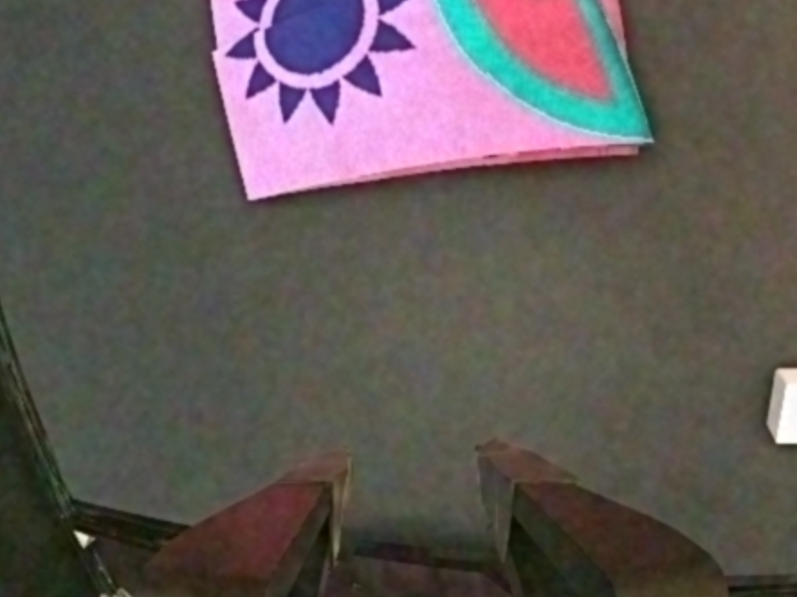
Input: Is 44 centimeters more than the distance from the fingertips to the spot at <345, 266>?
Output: yes
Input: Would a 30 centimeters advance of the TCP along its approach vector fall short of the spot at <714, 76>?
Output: no
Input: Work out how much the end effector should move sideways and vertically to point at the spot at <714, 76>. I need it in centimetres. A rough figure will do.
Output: right 15 centimeters, then up 11 centimeters
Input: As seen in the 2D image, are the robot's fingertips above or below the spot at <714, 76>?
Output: below
